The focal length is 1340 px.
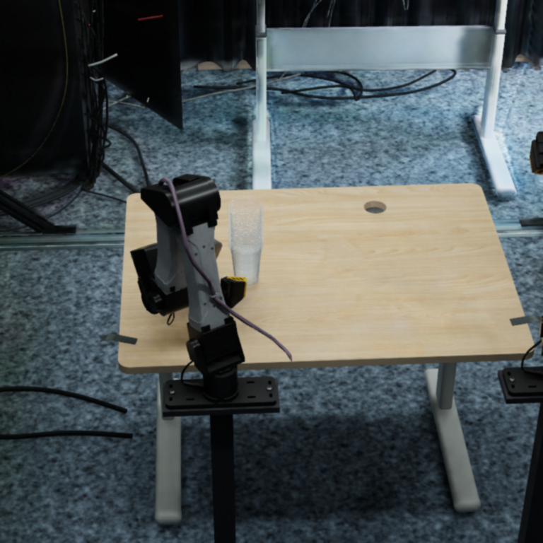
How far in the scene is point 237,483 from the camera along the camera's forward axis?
3.088 meters

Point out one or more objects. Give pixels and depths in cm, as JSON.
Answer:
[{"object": "clear plastic cup", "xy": [242, 267], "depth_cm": 265.6}]

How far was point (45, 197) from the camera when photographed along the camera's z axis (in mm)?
4039

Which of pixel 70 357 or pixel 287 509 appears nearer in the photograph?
pixel 287 509

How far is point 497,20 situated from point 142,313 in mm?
1894

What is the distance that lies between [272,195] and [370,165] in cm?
128.2

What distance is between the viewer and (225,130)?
437.6cm

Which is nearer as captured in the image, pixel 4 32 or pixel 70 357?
pixel 70 357

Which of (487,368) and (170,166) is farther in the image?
(170,166)

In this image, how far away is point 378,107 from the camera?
14.761ft

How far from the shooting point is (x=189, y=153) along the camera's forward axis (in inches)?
167.64

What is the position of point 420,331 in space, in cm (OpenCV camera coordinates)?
(28.8, 11.7, 258.3)

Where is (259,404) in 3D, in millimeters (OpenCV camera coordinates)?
(-22, 238, 2393)

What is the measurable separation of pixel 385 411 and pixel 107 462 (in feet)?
2.267

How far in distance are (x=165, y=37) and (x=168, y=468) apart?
1.640m

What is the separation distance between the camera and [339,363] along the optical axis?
2521mm

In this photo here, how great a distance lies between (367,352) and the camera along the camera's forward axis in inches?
99.74

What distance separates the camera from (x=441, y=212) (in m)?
2.916
